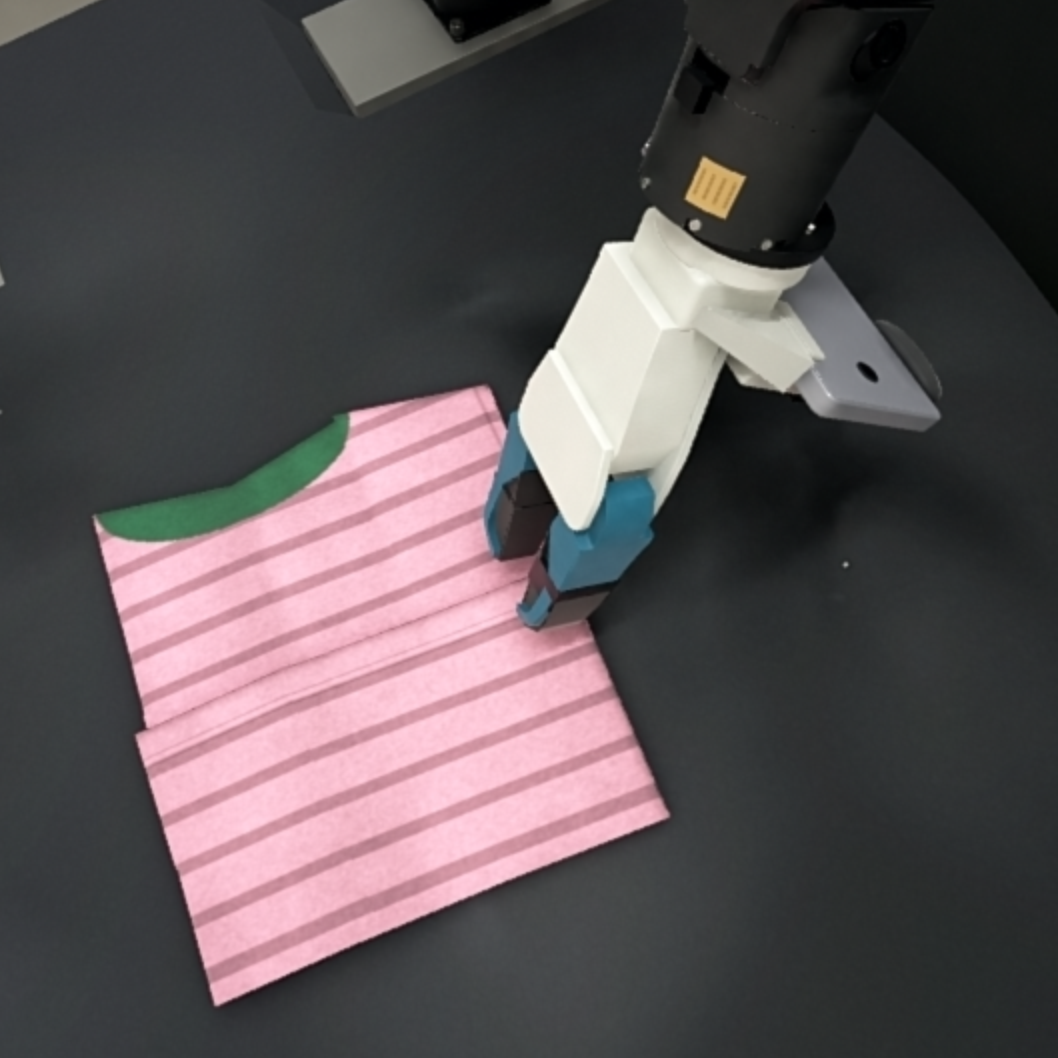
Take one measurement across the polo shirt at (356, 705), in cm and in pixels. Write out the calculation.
Physical size: about 25.9 cm
Endpoints: (259, 470), (441, 907)
Apparent size = sqrt((441 - 259)^2 + (907 - 470)^2) = 473 px
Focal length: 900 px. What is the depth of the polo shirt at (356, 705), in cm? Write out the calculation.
Distance = focal length * physical size / apparent size = 900 * 25.9 / 473 = 49.3 cm
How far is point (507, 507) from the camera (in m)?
0.43
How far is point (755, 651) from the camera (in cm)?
46.5
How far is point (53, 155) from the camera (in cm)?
64.3
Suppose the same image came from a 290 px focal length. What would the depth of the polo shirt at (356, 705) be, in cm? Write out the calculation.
Distance = focal length * physical size / apparent size = 290 * 25.9 / 473 = 15.9 cm
